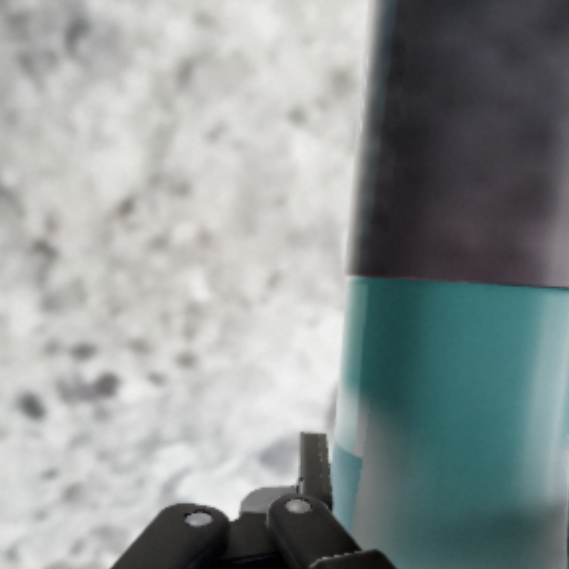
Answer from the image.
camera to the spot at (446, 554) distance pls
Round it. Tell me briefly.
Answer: Depth: 12 centimetres.
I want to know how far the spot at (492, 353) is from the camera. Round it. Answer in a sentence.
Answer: It's roughly 12 centimetres from the lens.
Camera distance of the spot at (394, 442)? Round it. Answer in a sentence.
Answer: The spot at (394, 442) sits about 12 centimetres away.
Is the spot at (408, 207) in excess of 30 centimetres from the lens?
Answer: nope
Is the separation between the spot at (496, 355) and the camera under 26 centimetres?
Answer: yep
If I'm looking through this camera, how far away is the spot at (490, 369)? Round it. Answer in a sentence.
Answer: Its depth is about 12 centimetres.
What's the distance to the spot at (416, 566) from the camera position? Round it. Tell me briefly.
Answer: Depth: 12 centimetres.
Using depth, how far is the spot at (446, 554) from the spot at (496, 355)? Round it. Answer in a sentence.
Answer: It's about 4 centimetres.
